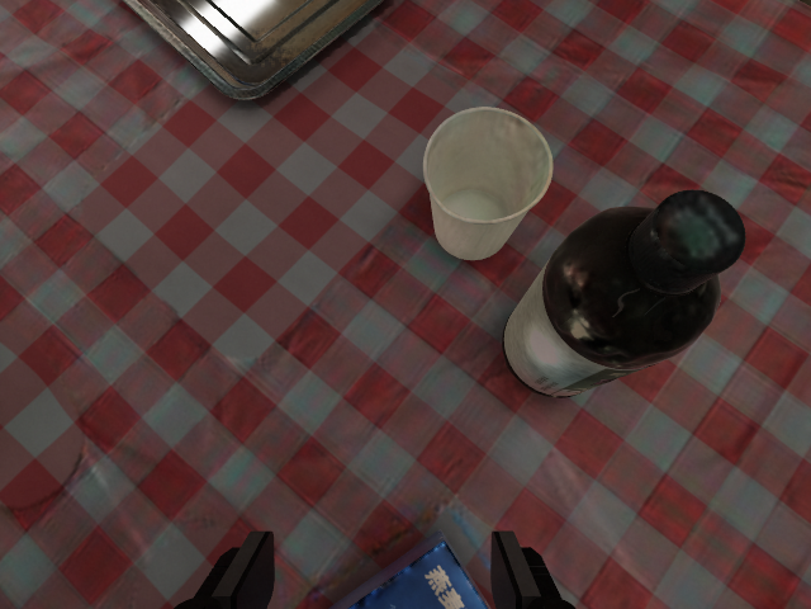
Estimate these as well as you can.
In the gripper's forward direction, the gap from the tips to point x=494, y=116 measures 14.5 cm.
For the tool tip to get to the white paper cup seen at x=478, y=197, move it 6.0 cm right, 14.7 cm up and 21.0 cm forward.
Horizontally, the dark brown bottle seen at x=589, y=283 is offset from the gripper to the right.
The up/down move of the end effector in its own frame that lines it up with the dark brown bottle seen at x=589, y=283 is 9.0 cm up.
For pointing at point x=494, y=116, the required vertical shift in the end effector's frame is up.
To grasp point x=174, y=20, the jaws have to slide left.
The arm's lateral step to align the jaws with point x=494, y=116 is 6.0 cm right.
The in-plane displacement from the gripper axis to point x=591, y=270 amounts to 7.7 cm right and 9.5 cm up.
